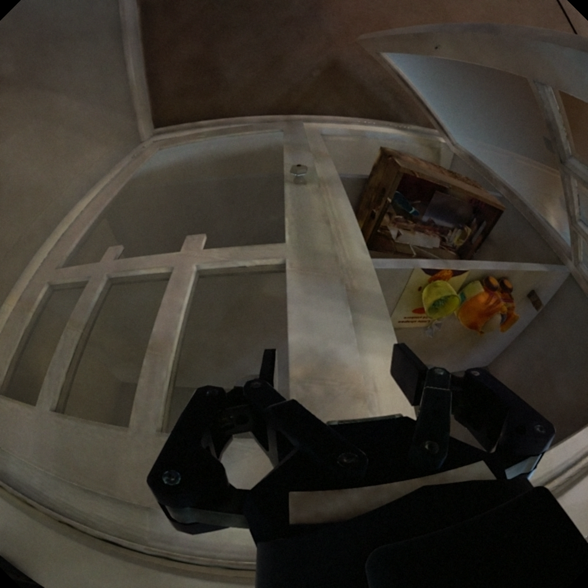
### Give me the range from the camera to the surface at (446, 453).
6.3 cm

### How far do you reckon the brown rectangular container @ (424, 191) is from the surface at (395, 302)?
30.3 cm

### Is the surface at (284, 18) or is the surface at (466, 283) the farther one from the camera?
the surface at (284, 18)

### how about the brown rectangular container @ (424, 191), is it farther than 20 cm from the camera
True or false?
true

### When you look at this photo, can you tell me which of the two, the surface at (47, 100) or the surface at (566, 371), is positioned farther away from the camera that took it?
the surface at (566, 371)

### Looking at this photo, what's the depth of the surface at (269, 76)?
66.7 cm

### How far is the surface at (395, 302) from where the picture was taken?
41.5 cm

